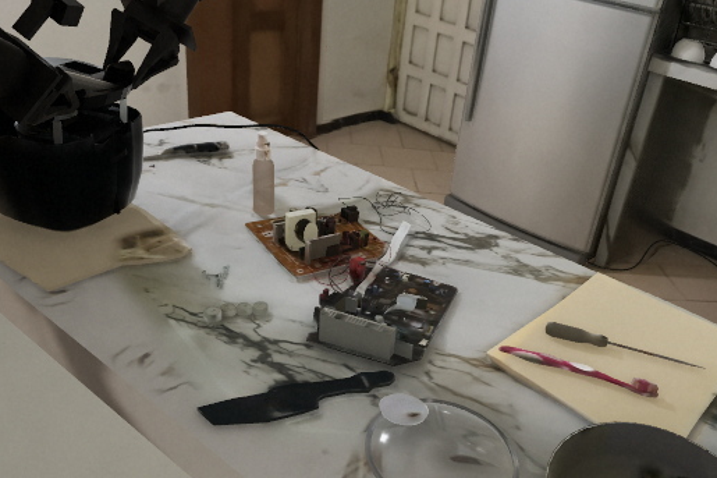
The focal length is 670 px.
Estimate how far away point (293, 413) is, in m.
0.659
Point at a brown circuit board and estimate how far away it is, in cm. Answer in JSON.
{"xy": [298, 234], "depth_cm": 91.5}
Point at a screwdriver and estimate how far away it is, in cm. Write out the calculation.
Location: (561, 330)
Opposite edges: (545, 327), (702, 366)
Size in pixels = sqrt((702 - 545)^2 + (366 - 327)^2) = 162 px
Actual size: about 19.8 cm
Depth = focal length * actual size / size in pixels = 670 * 19.8 / 162 = 81.9 cm
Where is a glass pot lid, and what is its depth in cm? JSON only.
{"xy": [443, 455], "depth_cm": 62.1}
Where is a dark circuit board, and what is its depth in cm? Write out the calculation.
Location: (391, 314)
Opposite edges: (318, 294), (435, 331)
Size in pixels = sqrt((435 - 318)^2 + (331 - 294)^2) = 123 px
Actual size: about 14.7 cm
Depth = focal length * actual size / size in pixels = 670 * 14.7 / 123 = 80.1 cm
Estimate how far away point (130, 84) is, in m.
0.859
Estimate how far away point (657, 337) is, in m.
0.870
